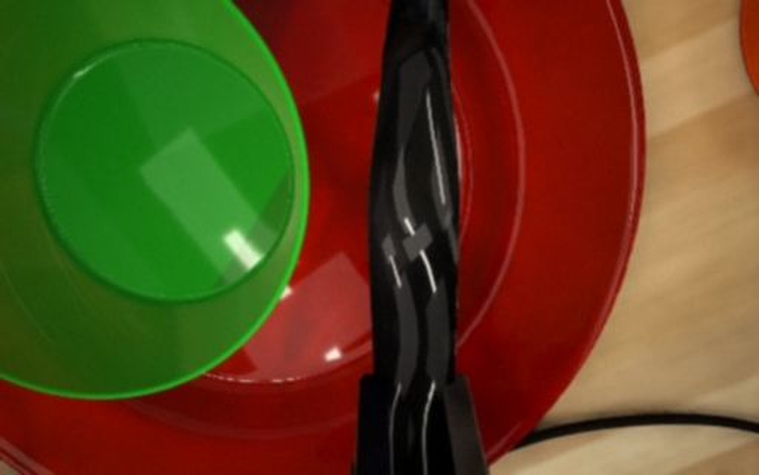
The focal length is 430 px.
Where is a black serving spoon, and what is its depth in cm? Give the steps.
Position in the image: (405, 293)
Endpoints: (367, 237), (459, 237)
Size in the image = 459 - 367 = 92 px
Actual size ~ 1.8 cm
Depth = focal length * actual size / size in the image = 430 * 1.8 / 92 = 8.4 cm
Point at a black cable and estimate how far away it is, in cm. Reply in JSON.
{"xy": [583, 426], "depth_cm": 16.9}
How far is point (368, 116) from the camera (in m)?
0.15
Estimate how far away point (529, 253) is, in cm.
14.6
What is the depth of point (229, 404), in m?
0.17
